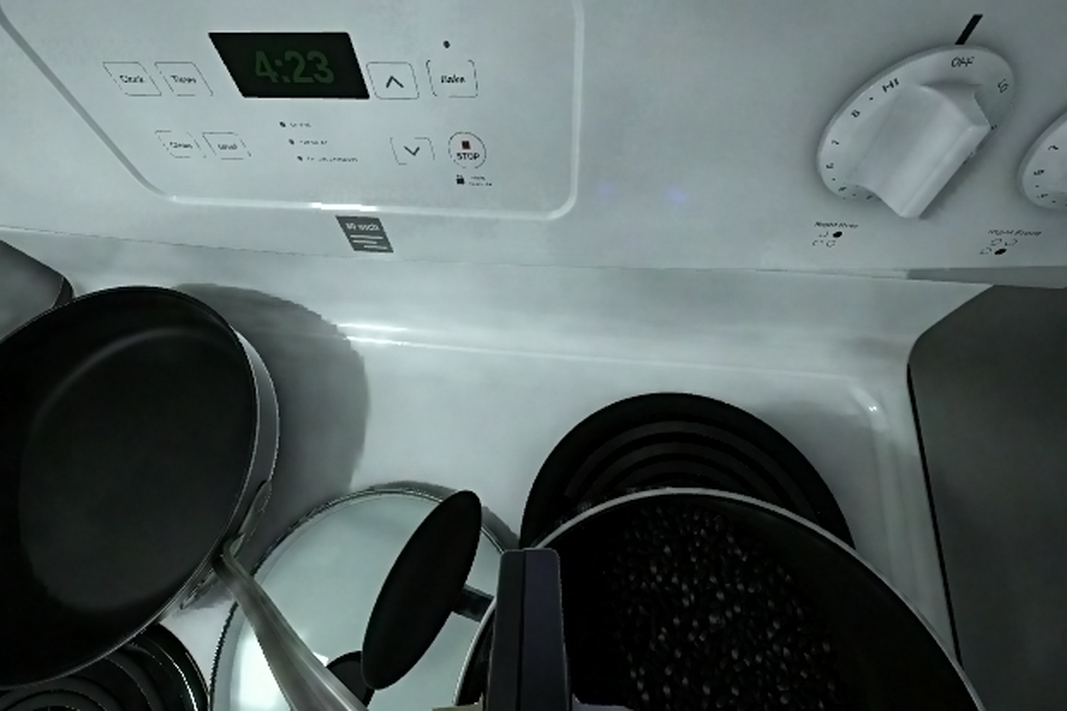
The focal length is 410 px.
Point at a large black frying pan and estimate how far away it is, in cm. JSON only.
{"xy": [57, 492], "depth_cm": 33.7}
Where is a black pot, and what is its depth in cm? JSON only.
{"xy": [887, 655], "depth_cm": 21.3}
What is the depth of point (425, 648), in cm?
20.0
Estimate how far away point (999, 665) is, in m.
0.261
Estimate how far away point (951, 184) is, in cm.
16.8
